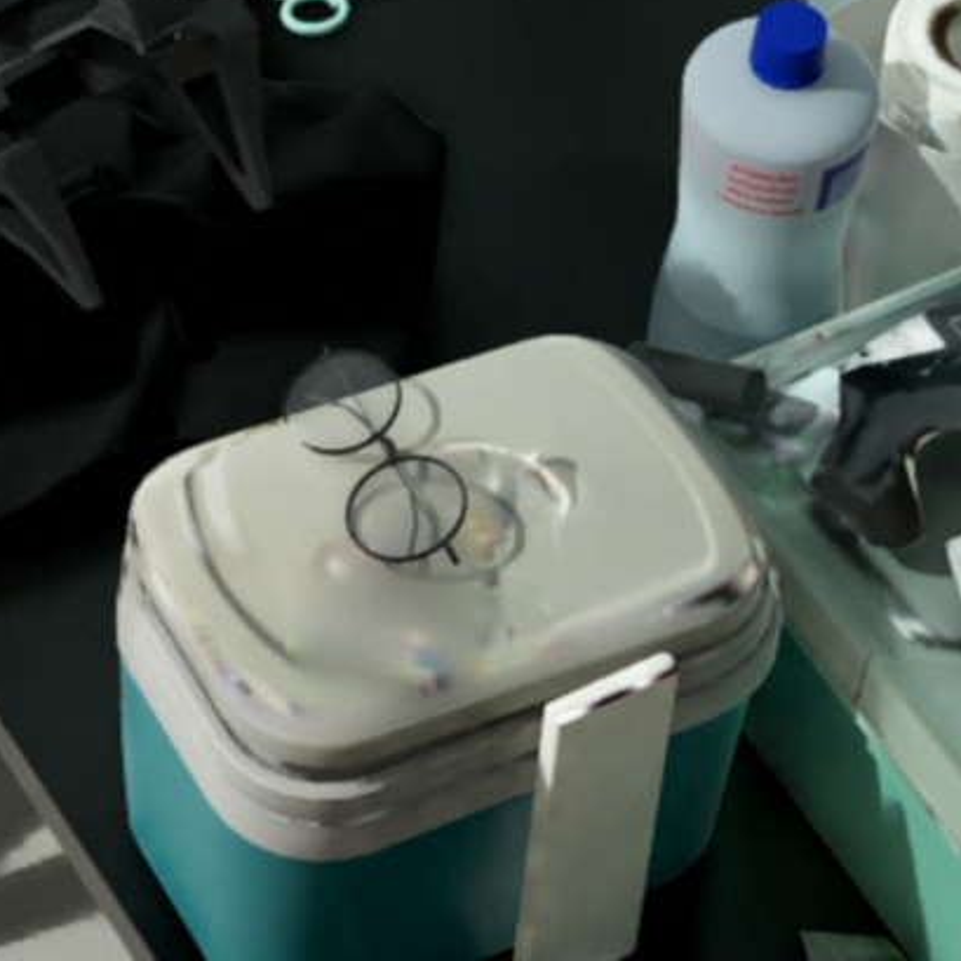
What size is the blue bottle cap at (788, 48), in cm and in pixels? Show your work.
Real size ≈ 3.6 cm
Endpoints: (785, 82), (794, 0)
Apparent size = sqrt((794 - 785)^2 + (82 - 0)^2) = 82 px
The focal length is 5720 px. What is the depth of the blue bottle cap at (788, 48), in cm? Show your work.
Distance = focal length * real size / apparent size = 5720 * 3.6 / 82 = 251.1 cm
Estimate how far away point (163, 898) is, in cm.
240.7
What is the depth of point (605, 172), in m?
2.686
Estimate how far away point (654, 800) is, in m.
2.313
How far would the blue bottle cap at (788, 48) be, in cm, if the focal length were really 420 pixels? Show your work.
Distance = focal length * real size / apparent size = 420 * 3.6 / 82 = 18.4 cm
